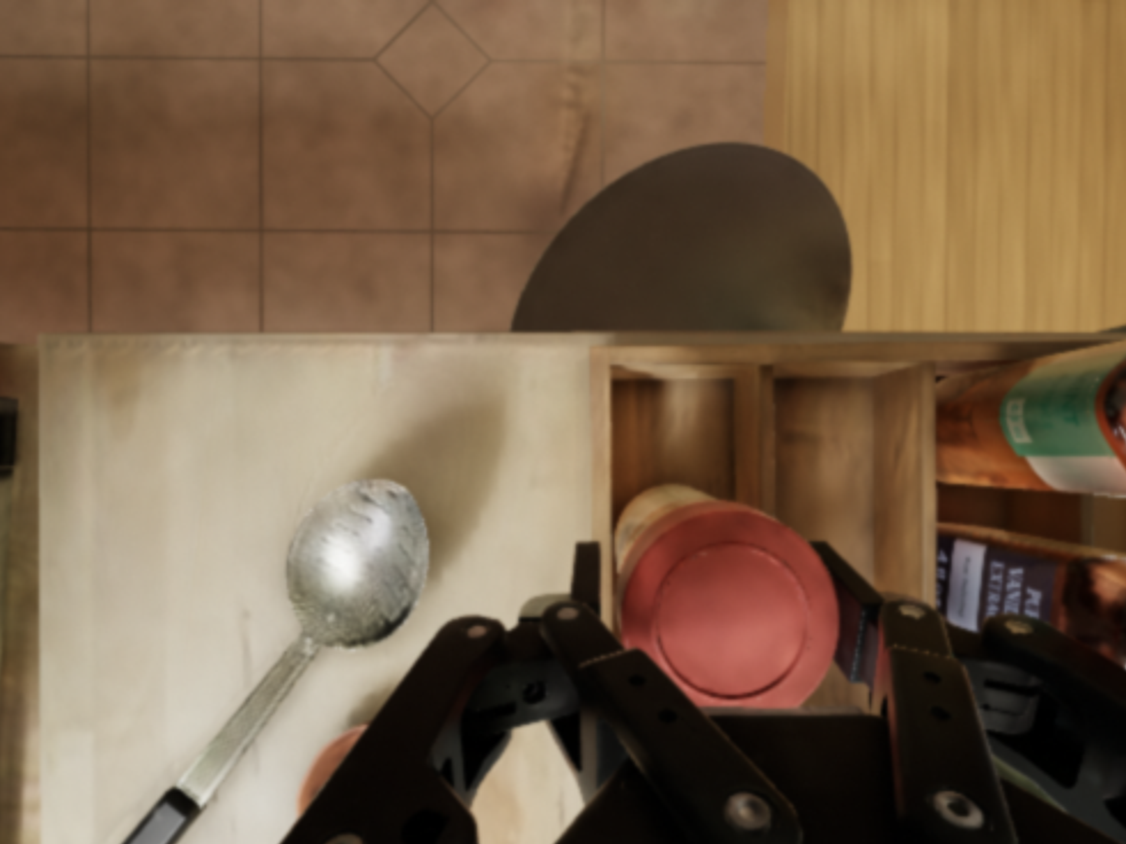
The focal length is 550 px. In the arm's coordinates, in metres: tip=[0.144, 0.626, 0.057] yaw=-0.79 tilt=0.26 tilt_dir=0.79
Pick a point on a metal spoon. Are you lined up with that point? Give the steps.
Metal spoon: at (363, 524)
Spot straight below the gripper: (660, 527)
Offset right in the picture ≈ -0.130 m
Offset up in the picture ≈ 0.004 m
Picture right, in the arm's axes = (cos(yaw), sin(yaw)) = (cos(-0.79), sin(-0.79)) = (0.704, -0.710)
Picture up, in the arm's axes = (-sin(yaw), cos(yaw)) = (0.710, 0.704)
Move = offset right × picture right + offset up × picture up = -0.130 × (0.704, -0.710) + 0.004 × (0.710, 0.704) = (-0.089, 0.095) m
Goal = tip + move = (0.144, 0.626) + (-0.089, 0.095) = (0.055, 0.721) m
Distance to move = √((-0.089)² + 0.095²) = 0.130 m
Lined up (within 0.02 m)? 0.130 ≥ 0.02, so no
